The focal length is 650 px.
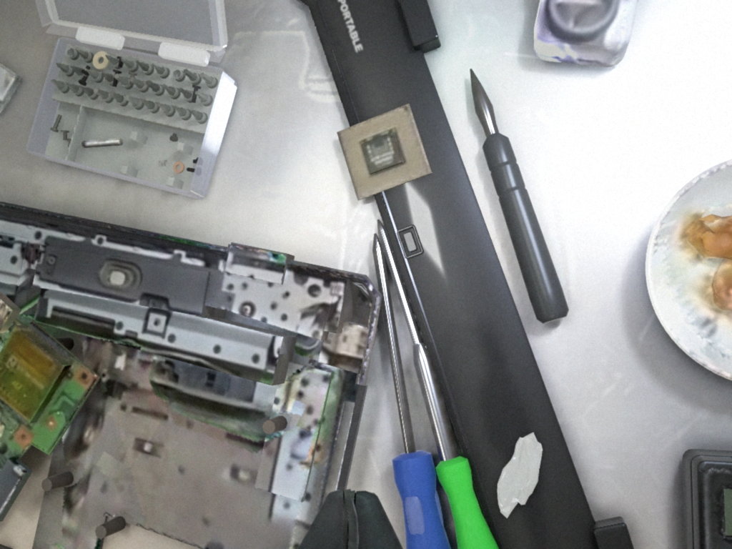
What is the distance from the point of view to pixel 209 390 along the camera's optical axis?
30.8cm

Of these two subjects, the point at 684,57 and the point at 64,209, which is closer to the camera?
the point at 684,57

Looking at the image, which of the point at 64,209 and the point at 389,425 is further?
the point at 64,209

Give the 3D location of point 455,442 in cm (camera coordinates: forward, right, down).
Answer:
(28.1, 3.9, 7.3)

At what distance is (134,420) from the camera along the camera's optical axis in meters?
0.32

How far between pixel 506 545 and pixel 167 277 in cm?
18.6

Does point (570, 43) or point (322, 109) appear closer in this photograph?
point (570, 43)

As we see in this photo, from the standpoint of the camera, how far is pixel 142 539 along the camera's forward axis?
313mm

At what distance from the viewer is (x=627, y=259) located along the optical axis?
27.0cm

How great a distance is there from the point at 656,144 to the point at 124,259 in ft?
0.79

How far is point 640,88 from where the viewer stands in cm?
27.5

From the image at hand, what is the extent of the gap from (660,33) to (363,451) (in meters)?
0.22

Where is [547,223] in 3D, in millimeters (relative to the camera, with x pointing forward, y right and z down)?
(279, 78, -22)

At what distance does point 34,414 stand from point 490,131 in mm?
245

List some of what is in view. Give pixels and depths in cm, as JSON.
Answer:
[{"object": "beige cpu chip", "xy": [388, 166], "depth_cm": 29.1}, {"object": "green screwdriver", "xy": [454, 476], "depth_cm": 26.5}]

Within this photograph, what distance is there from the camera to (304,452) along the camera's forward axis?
0.956ft

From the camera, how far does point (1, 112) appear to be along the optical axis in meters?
0.35

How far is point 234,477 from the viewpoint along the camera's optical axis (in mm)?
302
